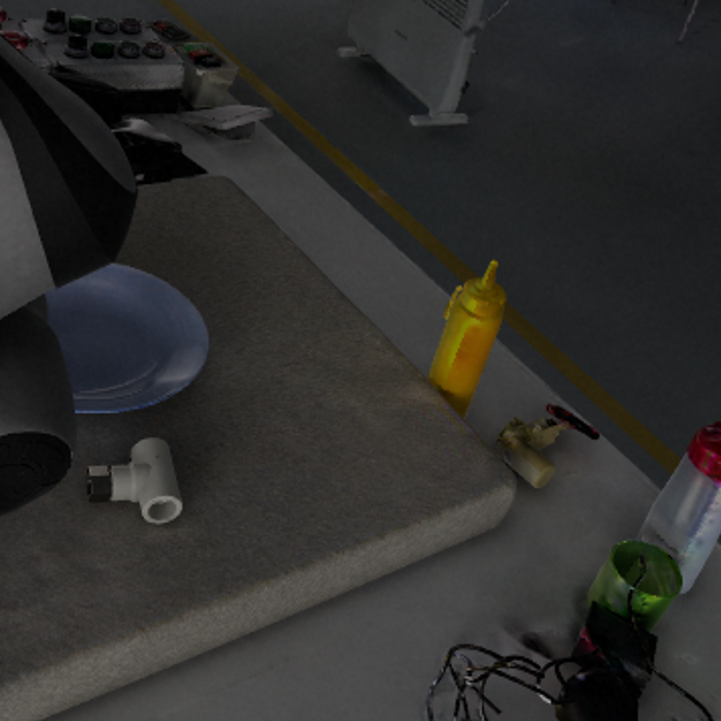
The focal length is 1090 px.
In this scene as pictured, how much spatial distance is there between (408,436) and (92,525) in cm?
28.3

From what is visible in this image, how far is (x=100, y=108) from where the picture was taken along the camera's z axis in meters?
1.222

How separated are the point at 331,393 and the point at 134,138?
17.07 inches

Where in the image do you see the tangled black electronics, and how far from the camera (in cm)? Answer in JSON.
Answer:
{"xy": [586, 709], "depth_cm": 80.2}

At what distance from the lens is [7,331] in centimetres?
54.2

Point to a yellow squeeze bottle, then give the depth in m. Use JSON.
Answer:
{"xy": [474, 333], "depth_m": 0.959}

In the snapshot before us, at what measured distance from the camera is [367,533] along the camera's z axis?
2.762 ft

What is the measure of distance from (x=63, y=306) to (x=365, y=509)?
32.5 centimetres

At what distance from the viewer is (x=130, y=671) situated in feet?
2.436

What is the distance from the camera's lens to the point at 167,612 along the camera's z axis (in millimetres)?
745

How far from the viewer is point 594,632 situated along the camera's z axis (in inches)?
33.40

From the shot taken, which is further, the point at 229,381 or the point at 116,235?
the point at 229,381

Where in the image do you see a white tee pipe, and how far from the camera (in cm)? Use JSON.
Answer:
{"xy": [152, 468], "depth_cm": 80.2}

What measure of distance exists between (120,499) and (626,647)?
0.393 m

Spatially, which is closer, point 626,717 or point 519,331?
point 626,717

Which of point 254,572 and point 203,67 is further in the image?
point 203,67

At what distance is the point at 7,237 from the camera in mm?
469

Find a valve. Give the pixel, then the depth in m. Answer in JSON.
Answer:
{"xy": [519, 440], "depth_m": 1.004}

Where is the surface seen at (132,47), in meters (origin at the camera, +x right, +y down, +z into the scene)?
(-0.286, -0.392, 1.337)

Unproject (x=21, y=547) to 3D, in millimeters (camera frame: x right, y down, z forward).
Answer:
(-234, 129, 756)

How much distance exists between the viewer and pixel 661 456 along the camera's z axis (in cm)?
225.0
